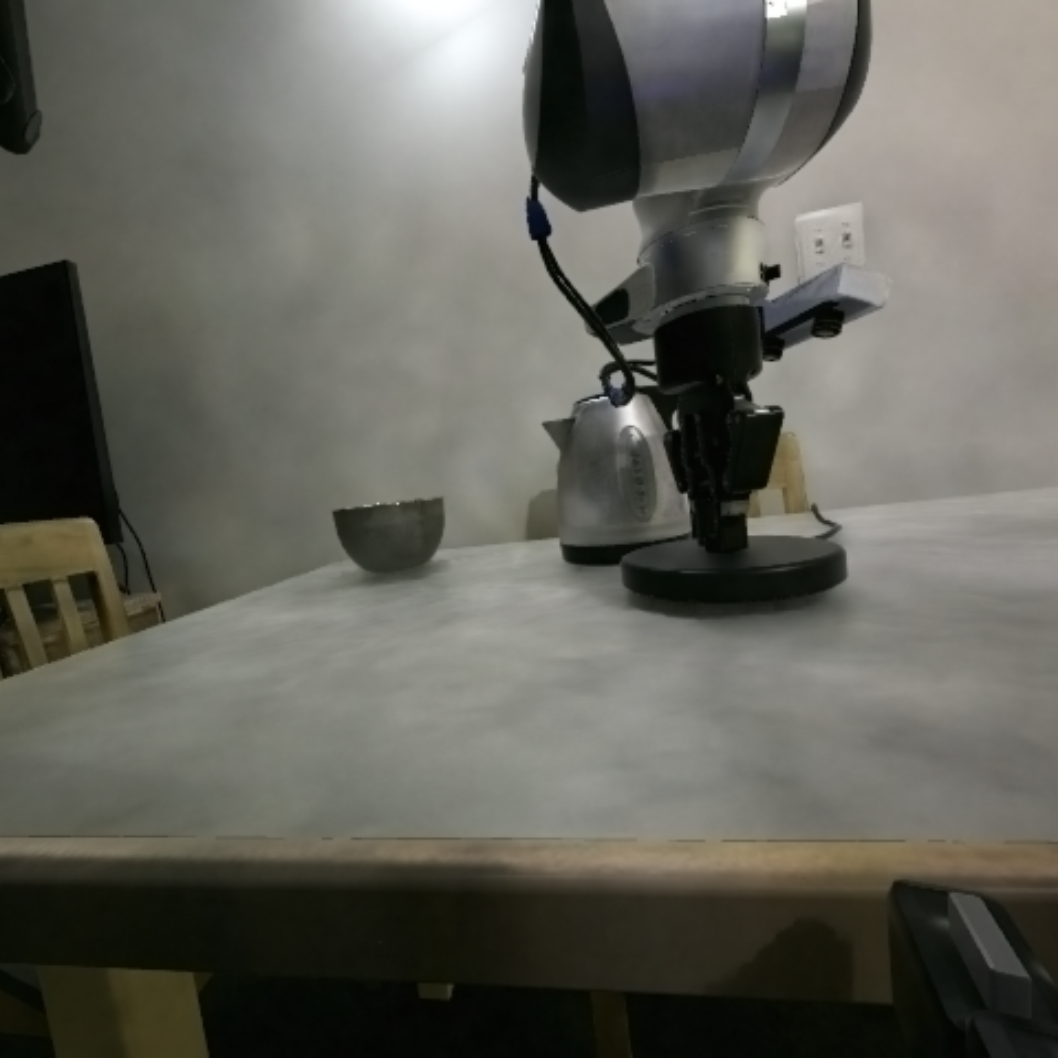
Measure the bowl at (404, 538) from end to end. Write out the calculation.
Actual span ≈ 13.8 cm
Edges: (342, 544), (442, 531)
Span in the image = √((442 - 342)² + (544 - 531)²) = 101 px
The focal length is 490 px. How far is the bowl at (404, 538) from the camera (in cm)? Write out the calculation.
Distance from the camera = focal length · actual span / span in the image = 490 · 13.8 / 101 = 67.0 cm
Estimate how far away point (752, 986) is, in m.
0.12
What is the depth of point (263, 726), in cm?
24.4
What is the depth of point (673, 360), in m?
0.36
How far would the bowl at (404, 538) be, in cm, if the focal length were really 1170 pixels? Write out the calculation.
Distance from the camera = focal length · actual span / span in the image = 1170 · 13.8 / 101 = 159.9 cm
